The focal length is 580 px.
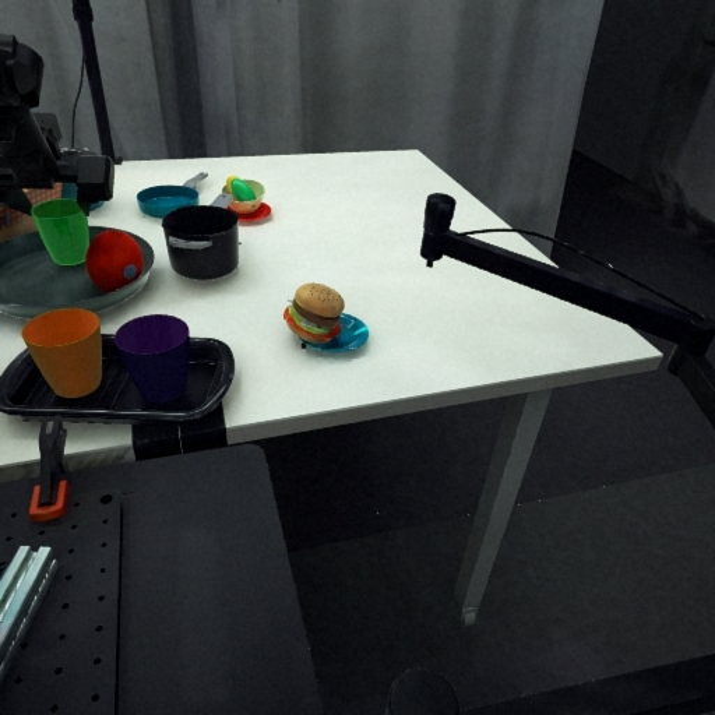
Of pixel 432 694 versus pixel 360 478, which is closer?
pixel 432 694

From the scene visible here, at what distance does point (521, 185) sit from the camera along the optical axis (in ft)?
7.30

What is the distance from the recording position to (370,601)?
133.8 cm

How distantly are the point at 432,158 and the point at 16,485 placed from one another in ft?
5.93

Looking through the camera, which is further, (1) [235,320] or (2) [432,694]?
(1) [235,320]

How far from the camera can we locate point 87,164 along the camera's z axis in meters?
0.79

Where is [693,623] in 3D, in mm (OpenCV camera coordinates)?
(771, 611, 1343)

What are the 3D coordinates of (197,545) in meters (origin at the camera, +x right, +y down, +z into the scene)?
(-0.141, 0.166, 0.515)

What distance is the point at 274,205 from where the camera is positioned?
3.815 ft

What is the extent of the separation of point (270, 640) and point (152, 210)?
841 mm

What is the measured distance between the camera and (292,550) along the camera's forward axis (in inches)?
56.36

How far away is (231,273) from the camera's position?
3.033 ft

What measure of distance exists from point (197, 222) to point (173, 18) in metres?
0.97

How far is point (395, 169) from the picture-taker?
1.38 metres

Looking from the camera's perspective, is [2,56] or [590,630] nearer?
[2,56]

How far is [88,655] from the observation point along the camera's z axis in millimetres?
421

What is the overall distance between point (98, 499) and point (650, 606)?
1.32 m
